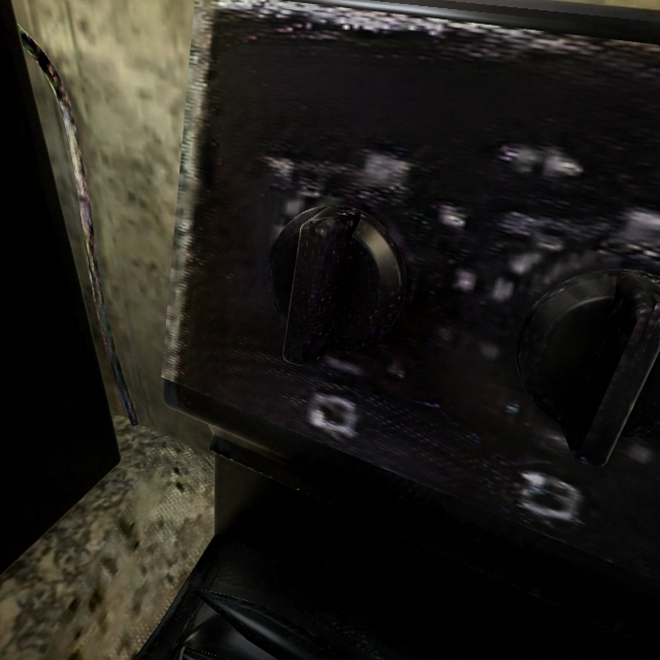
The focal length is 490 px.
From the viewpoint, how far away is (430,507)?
0.169 metres

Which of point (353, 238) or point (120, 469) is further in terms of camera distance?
point (120, 469)

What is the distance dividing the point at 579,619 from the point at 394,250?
0.612ft

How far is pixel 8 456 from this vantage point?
30.4cm

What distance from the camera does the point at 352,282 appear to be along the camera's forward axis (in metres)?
0.139

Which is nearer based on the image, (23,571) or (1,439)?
(1,439)

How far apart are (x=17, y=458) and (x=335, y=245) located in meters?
0.286

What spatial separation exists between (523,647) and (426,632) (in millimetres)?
48

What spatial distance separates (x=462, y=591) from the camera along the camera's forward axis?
0.234m

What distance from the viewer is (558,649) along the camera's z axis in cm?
22.4

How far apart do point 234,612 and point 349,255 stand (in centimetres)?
21.6

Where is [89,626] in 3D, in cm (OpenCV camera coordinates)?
(-15.5, 19.1, 31.9)

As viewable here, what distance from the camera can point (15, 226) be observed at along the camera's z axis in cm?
26.8

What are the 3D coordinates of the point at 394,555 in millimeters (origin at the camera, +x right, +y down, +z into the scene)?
(32, 110, 242)

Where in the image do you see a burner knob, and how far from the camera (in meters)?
(343, 272), 0.139 meters

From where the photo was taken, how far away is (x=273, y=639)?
25.1 cm

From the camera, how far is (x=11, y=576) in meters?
0.341

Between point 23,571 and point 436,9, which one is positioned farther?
point 23,571
